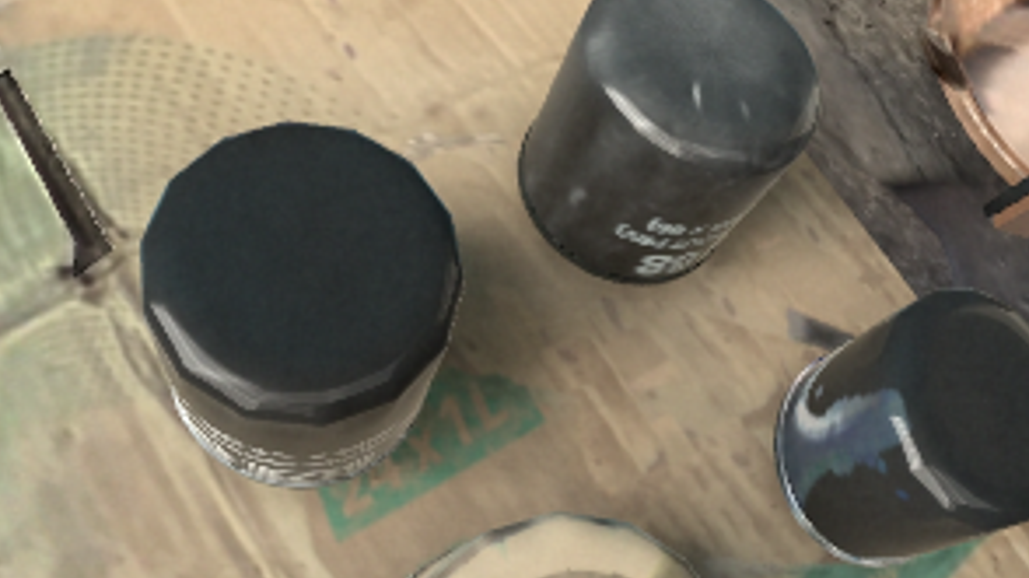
The width of the black oil filter at (628,145) is 61 mm.
The distance between the lens and the black oil filter at (628,145) is 207 mm.
